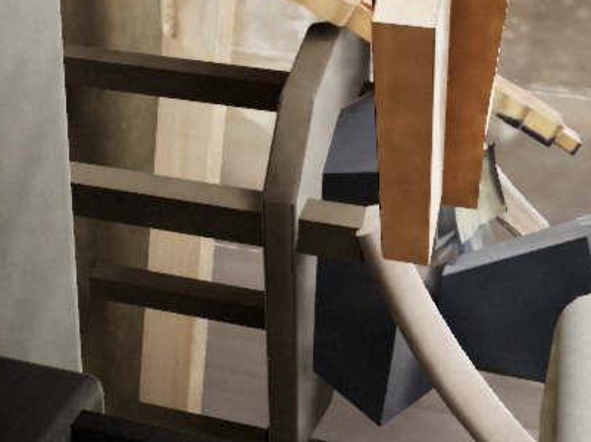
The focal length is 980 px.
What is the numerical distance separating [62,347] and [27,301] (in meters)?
0.080

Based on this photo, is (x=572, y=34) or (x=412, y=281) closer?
(x=412, y=281)

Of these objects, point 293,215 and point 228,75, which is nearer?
point 293,215

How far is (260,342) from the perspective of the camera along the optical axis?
1.528 m

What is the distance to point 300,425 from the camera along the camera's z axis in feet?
3.179

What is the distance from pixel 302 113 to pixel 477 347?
286mm

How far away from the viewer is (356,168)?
854mm

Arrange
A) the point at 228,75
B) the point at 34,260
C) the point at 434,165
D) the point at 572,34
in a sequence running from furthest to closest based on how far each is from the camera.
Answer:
the point at 572,34
the point at 228,75
the point at 34,260
the point at 434,165

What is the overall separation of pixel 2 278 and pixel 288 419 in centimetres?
40.3

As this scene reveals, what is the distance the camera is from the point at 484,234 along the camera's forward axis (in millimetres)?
1123

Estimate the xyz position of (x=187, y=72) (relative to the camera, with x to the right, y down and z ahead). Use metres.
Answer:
(-0.116, -0.160, 1.044)

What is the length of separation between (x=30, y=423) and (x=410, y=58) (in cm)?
42.8

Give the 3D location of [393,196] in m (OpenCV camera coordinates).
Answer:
(0.023, -0.006, 0.228)

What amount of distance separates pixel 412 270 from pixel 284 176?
0.135 m

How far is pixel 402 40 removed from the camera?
0.601 ft

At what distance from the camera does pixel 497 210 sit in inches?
39.40

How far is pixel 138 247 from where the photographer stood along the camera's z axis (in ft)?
4.682

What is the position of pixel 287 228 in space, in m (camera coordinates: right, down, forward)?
(-0.007, 0.006, 0.802)

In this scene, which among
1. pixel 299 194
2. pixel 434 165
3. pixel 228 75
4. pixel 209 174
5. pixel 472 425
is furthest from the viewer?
pixel 209 174

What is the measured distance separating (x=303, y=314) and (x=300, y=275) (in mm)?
57

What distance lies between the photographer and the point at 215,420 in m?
1.048

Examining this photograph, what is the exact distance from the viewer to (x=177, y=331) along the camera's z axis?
1.493 meters
